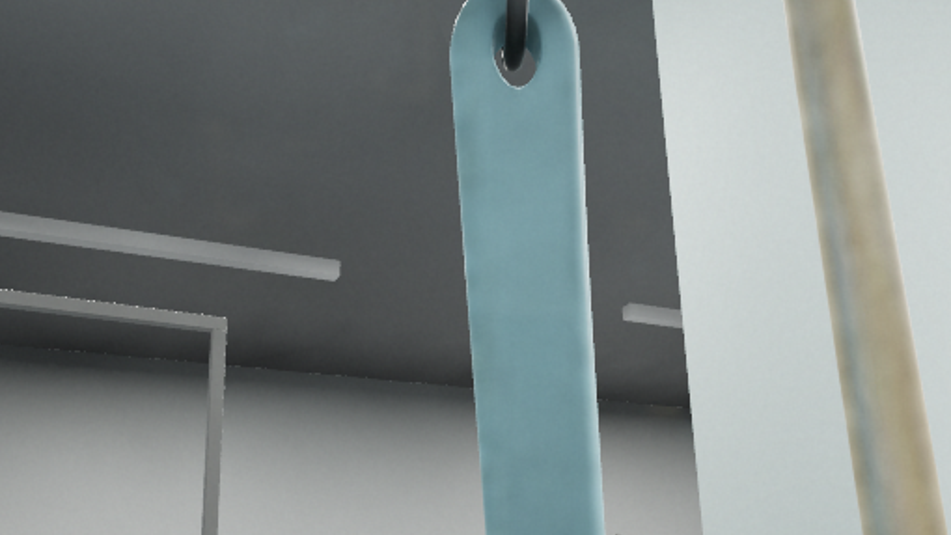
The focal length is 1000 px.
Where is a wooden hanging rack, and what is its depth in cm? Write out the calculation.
Location: (841, 185)
Edges: (839, 379), (918, 365)
Span in pixels = sqrt((918 - 839)^2 + (379 - 365)^2) = 80 px
Real span: about 1.5 cm
Depth = focal length * real span / span in pixels = 1000 * 1.5 / 80 = 18.8 cm
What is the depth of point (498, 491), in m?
0.153
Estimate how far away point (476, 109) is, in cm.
16.8
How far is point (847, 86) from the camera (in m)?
0.213
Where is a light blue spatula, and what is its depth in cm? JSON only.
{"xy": [532, 293], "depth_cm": 16.2}
